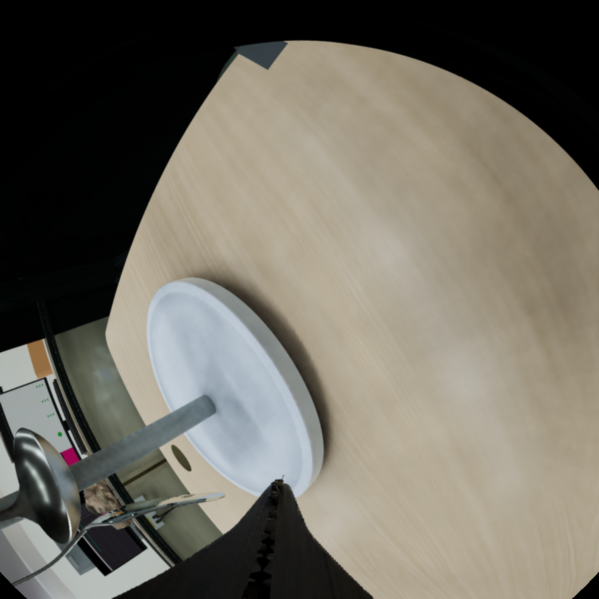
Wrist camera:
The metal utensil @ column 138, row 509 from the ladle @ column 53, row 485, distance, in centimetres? Looks like 6.0 cm.
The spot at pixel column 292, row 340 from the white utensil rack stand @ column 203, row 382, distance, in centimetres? Looks like 9.1 cm.
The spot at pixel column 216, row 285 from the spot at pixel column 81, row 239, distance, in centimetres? Looks like 138.2 cm.
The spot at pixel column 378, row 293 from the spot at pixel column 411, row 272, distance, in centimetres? Looks like 2.0 cm.
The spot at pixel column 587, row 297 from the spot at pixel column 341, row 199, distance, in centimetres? Looks like 12.7 cm.
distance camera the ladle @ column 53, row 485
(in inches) Estimated at 3.8 in.
